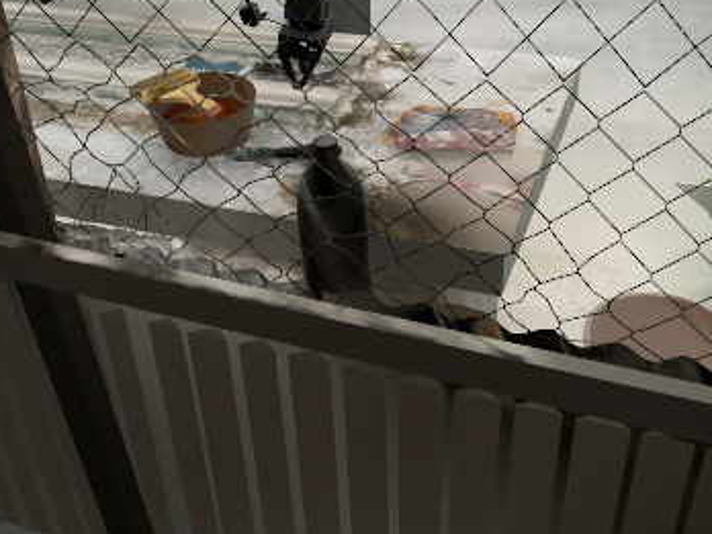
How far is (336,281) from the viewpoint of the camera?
126.9 cm

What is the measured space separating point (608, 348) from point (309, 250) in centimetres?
38.6

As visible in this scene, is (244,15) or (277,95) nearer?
(244,15)

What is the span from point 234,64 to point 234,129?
326 millimetres

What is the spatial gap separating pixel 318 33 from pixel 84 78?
0.485 m

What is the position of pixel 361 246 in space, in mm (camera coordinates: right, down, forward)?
(6, -26, 1258)

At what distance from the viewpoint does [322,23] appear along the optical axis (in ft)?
4.833

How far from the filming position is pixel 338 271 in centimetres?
126.0

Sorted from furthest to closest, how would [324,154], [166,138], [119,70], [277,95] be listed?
[119,70]
[277,95]
[166,138]
[324,154]

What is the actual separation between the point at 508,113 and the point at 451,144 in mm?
140

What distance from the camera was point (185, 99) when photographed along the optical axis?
4.816ft

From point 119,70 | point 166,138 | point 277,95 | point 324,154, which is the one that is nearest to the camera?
point 324,154

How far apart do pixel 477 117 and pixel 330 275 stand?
0.433 meters

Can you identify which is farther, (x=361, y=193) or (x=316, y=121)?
(x=316, y=121)

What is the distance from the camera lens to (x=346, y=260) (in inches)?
49.37

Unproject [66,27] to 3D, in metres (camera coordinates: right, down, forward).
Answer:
(-0.567, -0.469, 1.878)

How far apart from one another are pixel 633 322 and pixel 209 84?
2.537 feet

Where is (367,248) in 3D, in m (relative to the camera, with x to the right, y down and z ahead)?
(0.014, -0.024, 1.274)

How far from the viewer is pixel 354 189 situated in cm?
121.8

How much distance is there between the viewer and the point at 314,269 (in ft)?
4.163

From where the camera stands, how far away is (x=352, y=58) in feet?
5.639

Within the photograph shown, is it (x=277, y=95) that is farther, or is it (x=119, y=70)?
(x=119, y=70)

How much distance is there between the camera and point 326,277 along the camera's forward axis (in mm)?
1267
